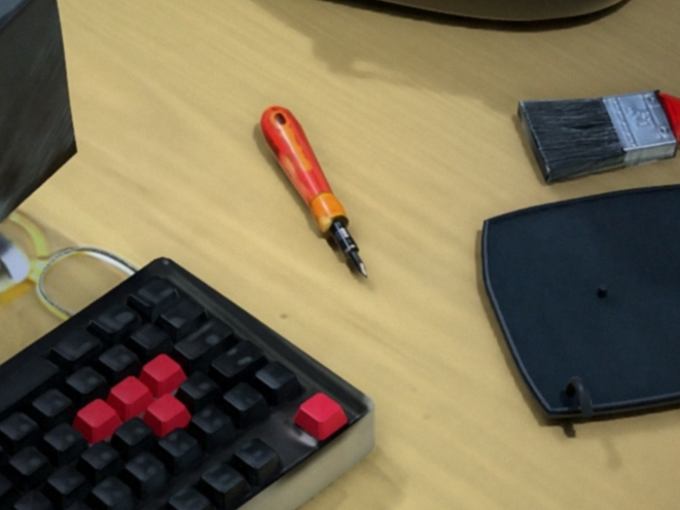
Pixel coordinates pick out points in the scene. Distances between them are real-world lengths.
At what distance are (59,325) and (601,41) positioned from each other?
1.117 feet

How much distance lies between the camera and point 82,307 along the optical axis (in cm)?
120.7

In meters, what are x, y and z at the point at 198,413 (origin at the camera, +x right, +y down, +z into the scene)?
(-0.062, 0.069, 1.121)

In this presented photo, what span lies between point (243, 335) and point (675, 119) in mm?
259

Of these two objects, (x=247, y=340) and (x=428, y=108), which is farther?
(x=428, y=108)

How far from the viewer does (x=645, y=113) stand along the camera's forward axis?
128.7cm

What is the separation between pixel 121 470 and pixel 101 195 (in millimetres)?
190

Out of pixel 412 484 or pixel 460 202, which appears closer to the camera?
pixel 412 484

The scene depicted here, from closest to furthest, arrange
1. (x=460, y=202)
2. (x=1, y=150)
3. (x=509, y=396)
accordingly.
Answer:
1. (x=1, y=150)
2. (x=509, y=396)
3. (x=460, y=202)

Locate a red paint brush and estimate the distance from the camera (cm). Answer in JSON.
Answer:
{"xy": [557, 129], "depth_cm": 127.6}

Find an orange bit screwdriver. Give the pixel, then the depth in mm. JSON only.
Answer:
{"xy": [294, 162], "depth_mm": 1252}

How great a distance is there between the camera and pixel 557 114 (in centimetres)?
128.2

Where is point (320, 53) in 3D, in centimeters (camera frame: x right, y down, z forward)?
(-1.0, -10.3, 132.5)

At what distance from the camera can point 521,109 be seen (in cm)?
128.6

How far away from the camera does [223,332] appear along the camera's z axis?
1.157 metres

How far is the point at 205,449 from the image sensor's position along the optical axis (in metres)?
1.121

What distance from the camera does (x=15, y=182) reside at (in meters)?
1.116

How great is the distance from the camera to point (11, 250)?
48.42 inches

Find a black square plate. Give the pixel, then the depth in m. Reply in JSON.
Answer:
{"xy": [659, 295], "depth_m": 1.219}

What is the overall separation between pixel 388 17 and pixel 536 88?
0.294ft
